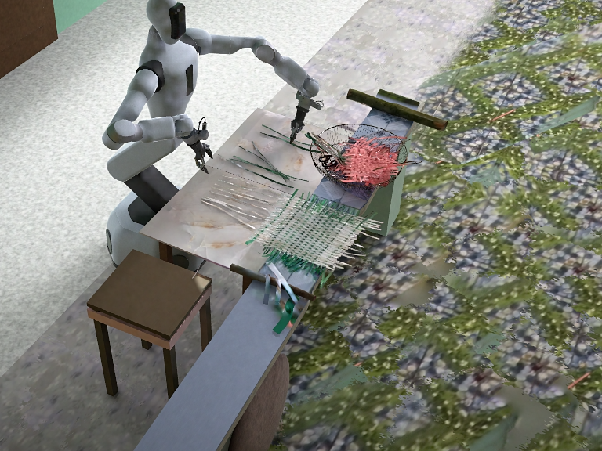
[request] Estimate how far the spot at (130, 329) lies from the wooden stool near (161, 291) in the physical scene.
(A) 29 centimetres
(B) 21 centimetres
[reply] B
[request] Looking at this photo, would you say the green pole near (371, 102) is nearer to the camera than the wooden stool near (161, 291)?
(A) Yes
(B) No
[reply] B
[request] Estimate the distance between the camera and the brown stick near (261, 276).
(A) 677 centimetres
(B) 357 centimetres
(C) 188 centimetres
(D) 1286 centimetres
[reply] B
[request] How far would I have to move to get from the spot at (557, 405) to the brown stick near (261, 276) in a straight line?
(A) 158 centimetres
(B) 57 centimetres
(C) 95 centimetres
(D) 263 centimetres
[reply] A
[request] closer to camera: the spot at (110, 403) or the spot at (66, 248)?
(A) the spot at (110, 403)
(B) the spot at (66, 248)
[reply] A
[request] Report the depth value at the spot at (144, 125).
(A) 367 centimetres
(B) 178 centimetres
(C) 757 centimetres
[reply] A
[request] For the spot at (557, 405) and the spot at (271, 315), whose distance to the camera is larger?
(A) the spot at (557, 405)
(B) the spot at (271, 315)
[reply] A
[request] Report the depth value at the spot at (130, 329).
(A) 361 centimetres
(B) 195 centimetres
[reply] A
